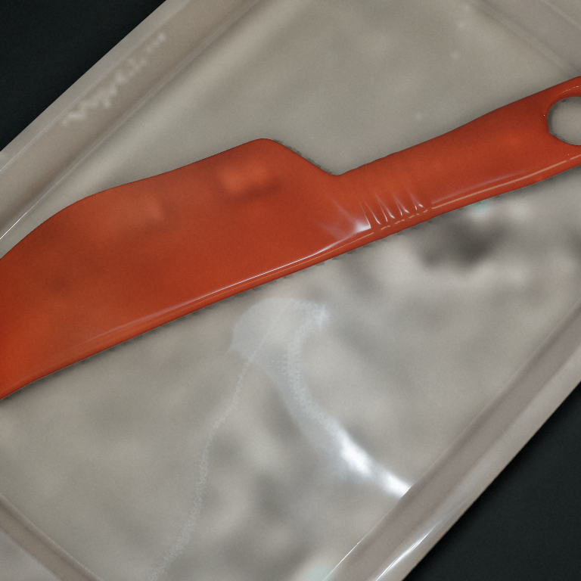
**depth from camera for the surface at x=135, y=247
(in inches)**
The camera is 20.9 in from the surface at x=135, y=247.

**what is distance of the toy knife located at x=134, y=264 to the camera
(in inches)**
The camera is 20.9 in from the toy knife located at x=134, y=264.

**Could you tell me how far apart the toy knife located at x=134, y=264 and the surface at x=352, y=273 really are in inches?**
Best guess: 2.2 in.

